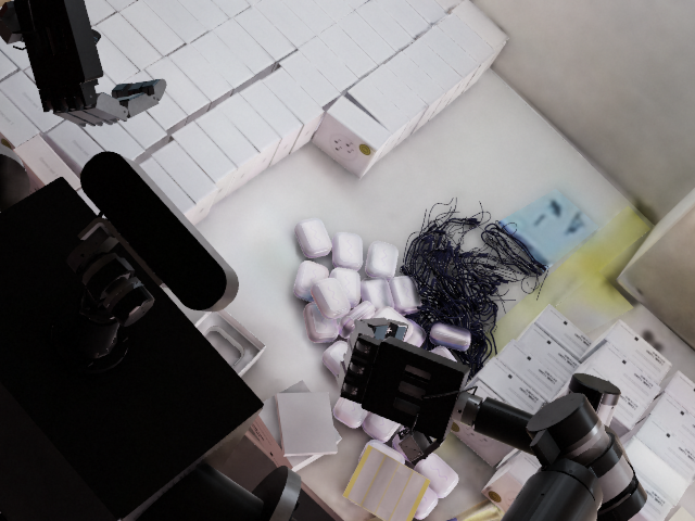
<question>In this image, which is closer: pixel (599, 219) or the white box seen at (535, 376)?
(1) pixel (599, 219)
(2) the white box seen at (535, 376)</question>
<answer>(2)</answer>
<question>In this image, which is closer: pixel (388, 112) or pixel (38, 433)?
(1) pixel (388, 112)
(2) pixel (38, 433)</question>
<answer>(2)</answer>
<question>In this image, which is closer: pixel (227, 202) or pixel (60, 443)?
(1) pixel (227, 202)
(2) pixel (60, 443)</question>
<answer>(2)</answer>
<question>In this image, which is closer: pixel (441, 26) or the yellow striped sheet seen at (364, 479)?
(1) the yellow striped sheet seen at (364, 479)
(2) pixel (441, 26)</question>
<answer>(1)</answer>
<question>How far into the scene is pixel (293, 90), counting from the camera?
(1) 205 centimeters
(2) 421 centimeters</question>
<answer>(1)</answer>
